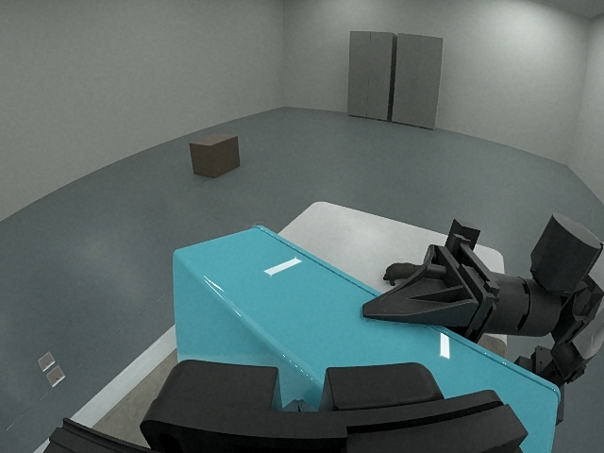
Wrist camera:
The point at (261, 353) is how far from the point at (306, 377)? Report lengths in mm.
34 mm
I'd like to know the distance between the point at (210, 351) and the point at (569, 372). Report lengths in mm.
568 mm
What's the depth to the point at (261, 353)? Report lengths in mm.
156 mm
